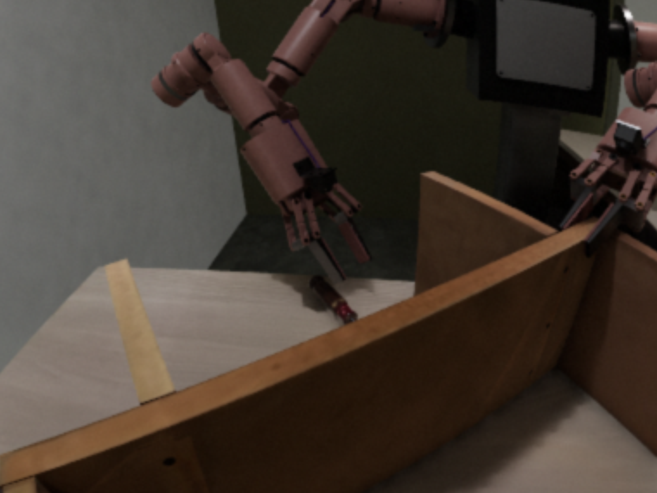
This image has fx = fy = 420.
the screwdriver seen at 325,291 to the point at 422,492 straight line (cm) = 28.4
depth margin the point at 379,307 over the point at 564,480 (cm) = 23.6
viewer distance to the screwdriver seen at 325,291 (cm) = 54.0
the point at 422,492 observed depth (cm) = 31.5
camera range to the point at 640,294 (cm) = 32.4
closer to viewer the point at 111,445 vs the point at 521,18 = point at 111,445
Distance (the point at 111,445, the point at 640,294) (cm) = 43.1
